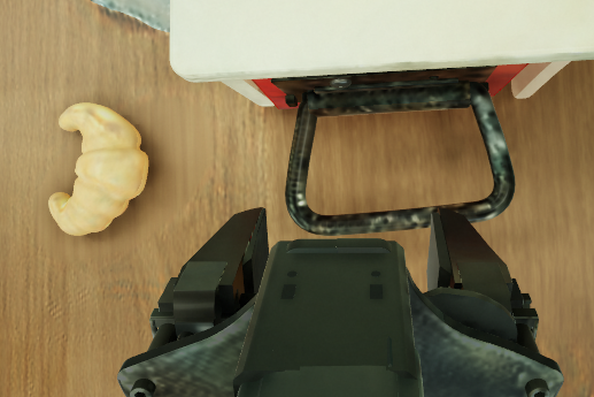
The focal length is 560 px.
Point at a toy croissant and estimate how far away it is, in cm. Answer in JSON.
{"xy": [116, 175], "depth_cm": 26.3}
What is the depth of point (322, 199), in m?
0.283
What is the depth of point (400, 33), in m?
0.181
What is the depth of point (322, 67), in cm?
18.2
